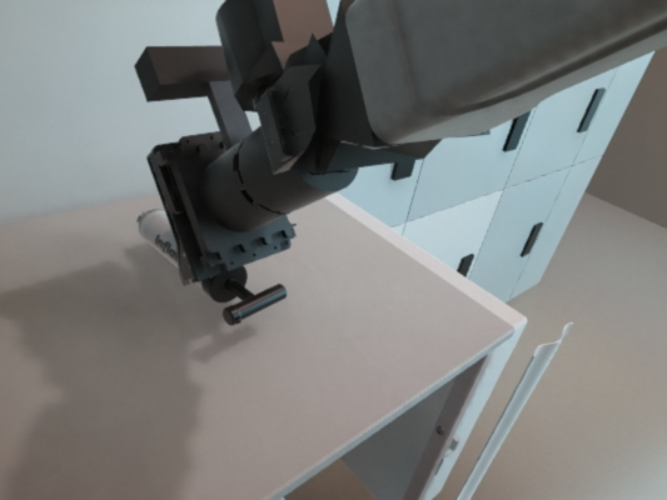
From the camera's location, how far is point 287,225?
1.224ft

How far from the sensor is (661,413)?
1.486 m

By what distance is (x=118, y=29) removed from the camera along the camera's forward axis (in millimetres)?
477

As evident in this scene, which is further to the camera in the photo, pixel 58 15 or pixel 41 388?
pixel 58 15

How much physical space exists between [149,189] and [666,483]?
4.788 ft

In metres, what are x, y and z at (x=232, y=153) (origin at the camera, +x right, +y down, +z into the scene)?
(-0.064, -0.061, 0.302)

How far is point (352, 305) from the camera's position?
1.513ft

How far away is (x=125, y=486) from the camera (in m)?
0.284

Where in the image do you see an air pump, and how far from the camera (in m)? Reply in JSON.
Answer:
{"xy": [222, 289], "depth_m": 0.393}

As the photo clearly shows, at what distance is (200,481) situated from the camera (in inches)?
11.60

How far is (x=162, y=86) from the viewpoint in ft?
0.976

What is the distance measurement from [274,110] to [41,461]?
0.256 meters

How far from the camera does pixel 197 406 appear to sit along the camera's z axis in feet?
1.111

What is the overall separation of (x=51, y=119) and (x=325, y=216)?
315 millimetres

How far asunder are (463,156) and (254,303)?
2.643ft

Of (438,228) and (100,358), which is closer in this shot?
(100,358)

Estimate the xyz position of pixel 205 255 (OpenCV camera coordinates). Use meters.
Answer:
(-0.089, 0.004, 0.331)

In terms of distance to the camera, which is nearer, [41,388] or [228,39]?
[228,39]
